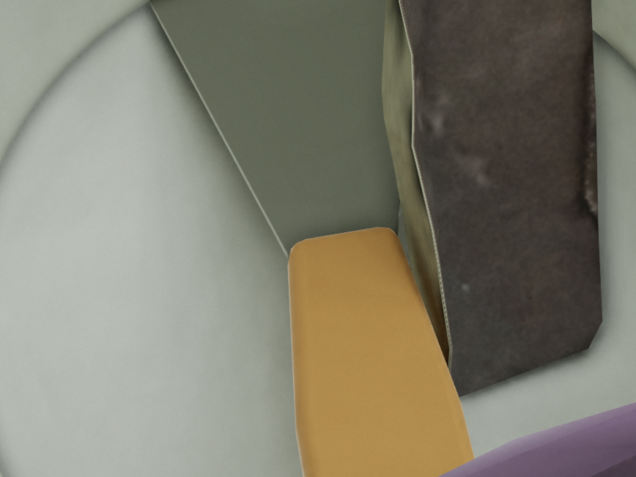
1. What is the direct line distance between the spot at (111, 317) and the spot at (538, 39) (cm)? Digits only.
10.9
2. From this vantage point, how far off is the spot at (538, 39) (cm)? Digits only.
49.2
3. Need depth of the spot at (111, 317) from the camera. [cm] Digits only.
51.6
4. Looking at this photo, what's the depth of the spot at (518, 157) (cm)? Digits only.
49.8
